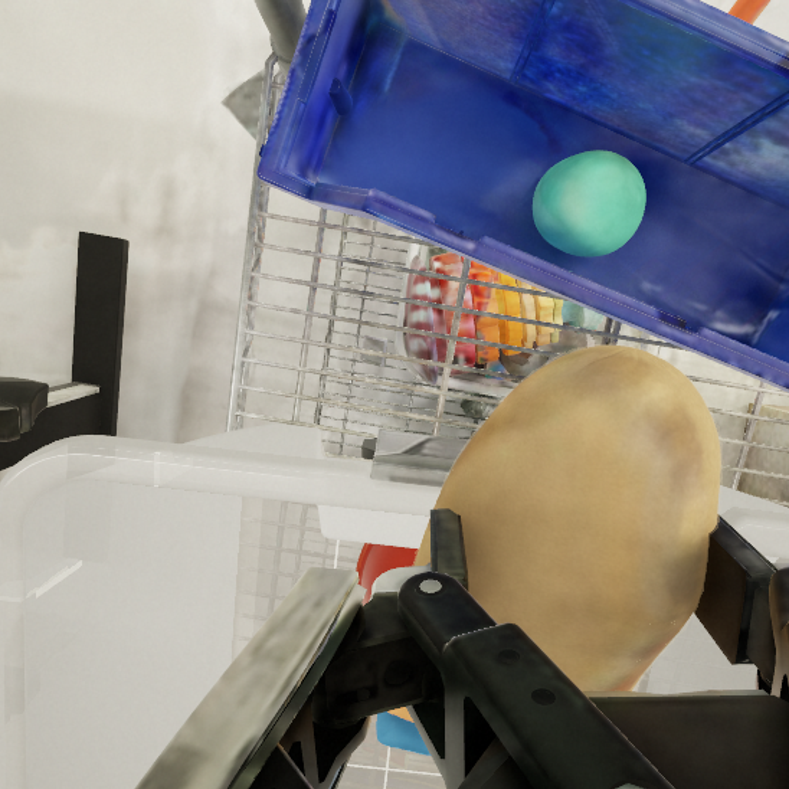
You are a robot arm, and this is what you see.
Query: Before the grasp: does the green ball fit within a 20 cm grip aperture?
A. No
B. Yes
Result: B. Yes
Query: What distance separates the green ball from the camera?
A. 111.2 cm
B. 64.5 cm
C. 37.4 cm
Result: C. 37.4 cm
